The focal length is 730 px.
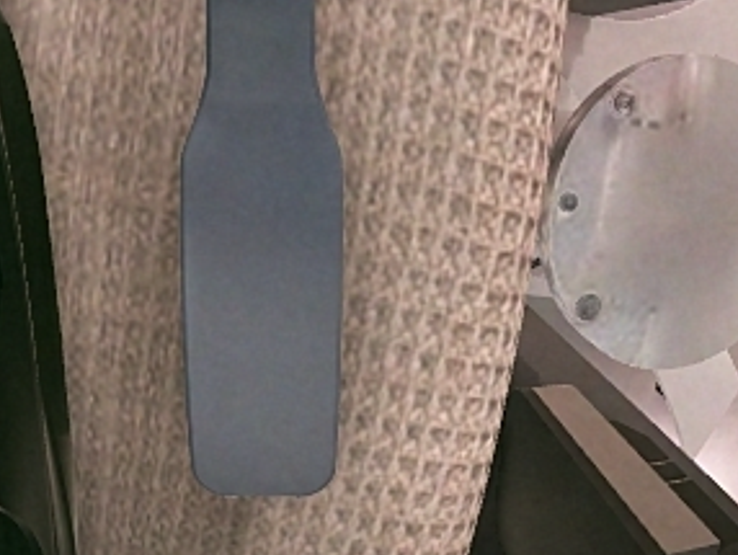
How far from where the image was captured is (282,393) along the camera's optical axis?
0.179 metres

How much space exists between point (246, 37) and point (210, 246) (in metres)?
0.049

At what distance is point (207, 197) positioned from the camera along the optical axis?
0.164 metres

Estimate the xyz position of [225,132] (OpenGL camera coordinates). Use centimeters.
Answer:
(-3.2, 3.2, -16.0)

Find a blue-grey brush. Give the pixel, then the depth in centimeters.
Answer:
(241, 388), 17.7 centimeters

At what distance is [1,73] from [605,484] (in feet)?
0.573

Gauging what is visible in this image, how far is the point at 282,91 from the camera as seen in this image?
0.159 meters

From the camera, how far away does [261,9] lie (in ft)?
0.491

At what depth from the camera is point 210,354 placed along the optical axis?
0.571 ft

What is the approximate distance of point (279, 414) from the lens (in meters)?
0.180

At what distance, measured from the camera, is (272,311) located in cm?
17.3

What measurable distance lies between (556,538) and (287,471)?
0.404 ft

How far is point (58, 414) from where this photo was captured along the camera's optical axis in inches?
7.86

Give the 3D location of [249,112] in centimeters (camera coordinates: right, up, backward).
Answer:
(-2.7, 3.7, -16.0)
